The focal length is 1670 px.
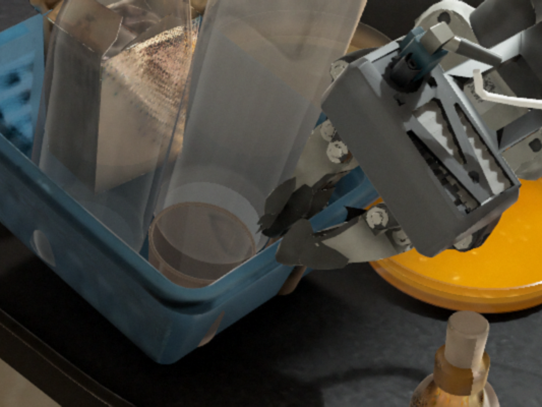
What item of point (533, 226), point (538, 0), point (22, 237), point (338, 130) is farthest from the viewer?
point (533, 226)

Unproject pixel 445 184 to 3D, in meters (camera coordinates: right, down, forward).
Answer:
(0.057, -0.006, 0.545)

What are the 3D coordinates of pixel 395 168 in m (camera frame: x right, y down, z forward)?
(0.041, -0.012, 0.550)

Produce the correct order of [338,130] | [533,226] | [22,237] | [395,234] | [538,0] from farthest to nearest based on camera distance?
[533,226] > [22,237] > [395,234] > [538,0] > [338,130]

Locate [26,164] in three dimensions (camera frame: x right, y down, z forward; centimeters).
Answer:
(-10.0, -1.6, 68.6)

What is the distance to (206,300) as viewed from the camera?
0.655 meters

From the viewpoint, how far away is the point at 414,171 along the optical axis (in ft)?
1.784

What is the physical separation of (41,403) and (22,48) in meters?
0.587

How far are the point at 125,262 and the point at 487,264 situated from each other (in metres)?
0.192

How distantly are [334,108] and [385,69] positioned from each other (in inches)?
0.90

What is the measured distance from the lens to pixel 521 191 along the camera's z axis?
817 mm

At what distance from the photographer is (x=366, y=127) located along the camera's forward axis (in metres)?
0.553

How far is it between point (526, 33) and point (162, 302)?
17.9 cm

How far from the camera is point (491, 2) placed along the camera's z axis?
63.7 centimetres

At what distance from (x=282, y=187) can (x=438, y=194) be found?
0.145m

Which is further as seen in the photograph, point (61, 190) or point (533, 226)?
point (533, 226)

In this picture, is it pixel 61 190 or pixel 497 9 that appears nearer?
pixel 497 9

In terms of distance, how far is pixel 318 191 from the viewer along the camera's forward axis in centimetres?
67.8

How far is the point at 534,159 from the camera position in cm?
63.3

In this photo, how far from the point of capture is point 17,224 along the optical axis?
0.734 meters

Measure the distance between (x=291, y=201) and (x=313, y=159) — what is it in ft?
0.066

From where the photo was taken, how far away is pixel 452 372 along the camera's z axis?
61.6 centimetres

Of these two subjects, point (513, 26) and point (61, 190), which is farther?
point (61, 190)
